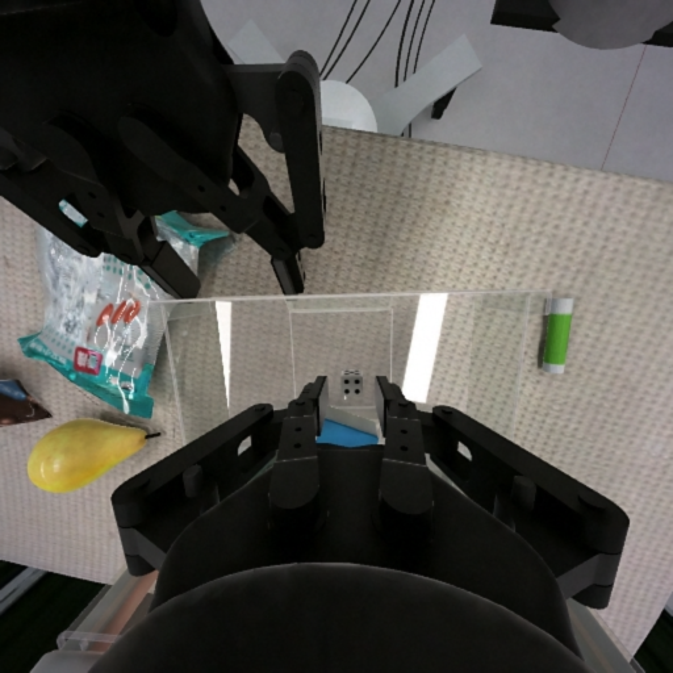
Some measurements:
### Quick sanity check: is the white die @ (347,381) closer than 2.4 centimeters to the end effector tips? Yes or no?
Yes.

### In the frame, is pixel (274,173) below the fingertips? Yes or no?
No.

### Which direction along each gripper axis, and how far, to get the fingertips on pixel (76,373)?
28.3 centimeters to the left, 1.7 centimeters down, 6.3 centimeters forward.

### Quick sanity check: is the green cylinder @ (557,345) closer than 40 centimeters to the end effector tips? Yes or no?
Yes.

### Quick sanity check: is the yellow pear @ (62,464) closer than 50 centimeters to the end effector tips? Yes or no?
Yes.

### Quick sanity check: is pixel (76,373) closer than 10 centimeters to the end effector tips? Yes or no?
No.

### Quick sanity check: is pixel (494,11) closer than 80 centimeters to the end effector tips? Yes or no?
Yes.

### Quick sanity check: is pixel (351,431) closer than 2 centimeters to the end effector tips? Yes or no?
No.

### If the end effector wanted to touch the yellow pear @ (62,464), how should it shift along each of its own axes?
28.0 centimeters to the left, 9.9 centimeters down, 3.4 centimeters forward.

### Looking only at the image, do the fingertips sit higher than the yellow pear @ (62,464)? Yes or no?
Yes.

